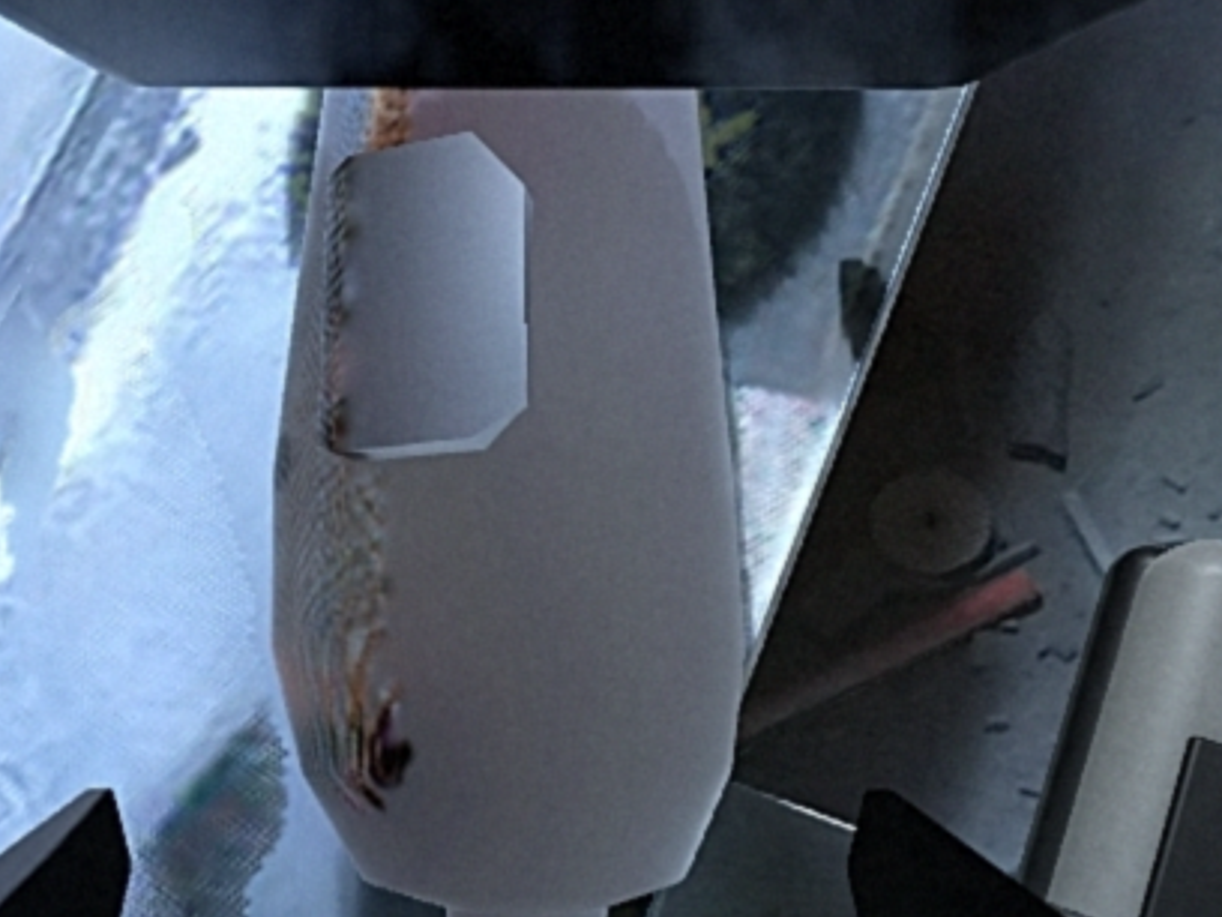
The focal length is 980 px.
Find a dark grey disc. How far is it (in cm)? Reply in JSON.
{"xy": [906, 504], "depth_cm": 87.8}
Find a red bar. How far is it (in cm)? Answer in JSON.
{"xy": [932, 636], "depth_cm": 83.7}
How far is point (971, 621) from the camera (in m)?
0.83
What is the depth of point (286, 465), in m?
0.12
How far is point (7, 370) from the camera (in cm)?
23.5
